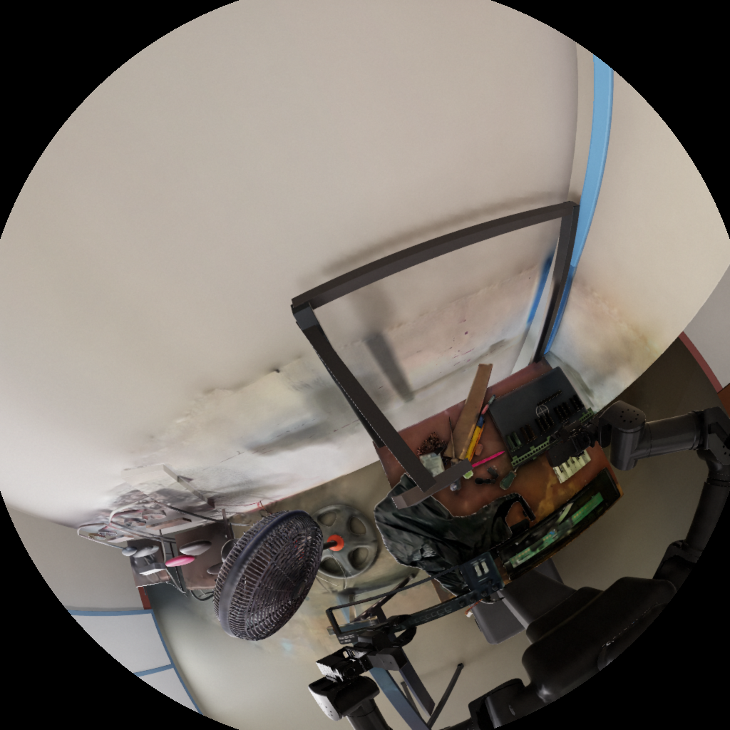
Q1. Of the dark grey fan at pixel 242,564 and the brown board at pixel 472,414, which has the smaller depth?
A1. the dark grey fan

Q2. How far apart, point to point, are the brown board at pixel 472,414 and the long green circuit board at pixel 553,535 in m? Roughly is fine.
A2. 0.50 metres

Q3. Which is further off, the long green circuit board at pixel 553,535 or the spot at pixel 597,436?
A3. the long green circuit board at pixel 553,535

Q4. Which is closer to the camera if you compare the spot at pixel 294,145 and the spot at pixel 95,448?
A4. the spot at pixel 294,145

Q5. Give me the range from the camera to the spot at pixel 500,250. Give it in m. Roughly is fine.
A5. 0.58 metres

Q6. camera to the spot at pixel 532,364 distance pls
Give it in m. Roughly is fine.
A6. 0.87 metres

